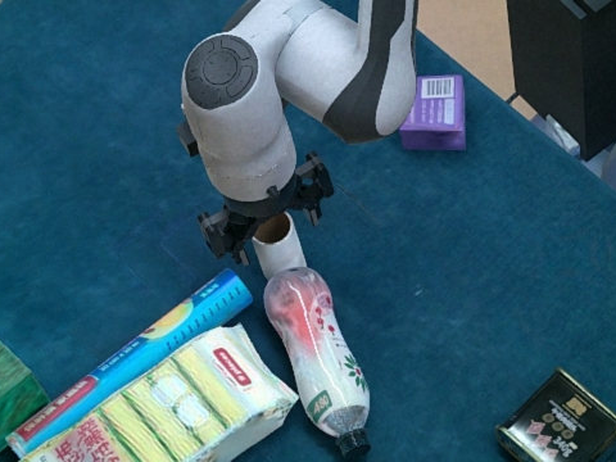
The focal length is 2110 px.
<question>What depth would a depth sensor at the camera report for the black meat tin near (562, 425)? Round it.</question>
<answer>About 2.1 meters</answer>
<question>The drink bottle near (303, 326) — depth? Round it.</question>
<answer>About 2.2 meters</answer>
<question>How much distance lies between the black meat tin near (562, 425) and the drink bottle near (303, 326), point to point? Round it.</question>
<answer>About 0.3 meters</answer>
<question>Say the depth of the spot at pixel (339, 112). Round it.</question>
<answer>About 1.9 meters</answer>
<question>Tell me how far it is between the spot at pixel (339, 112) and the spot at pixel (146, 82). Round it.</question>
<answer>About 0.5 meters</answer>
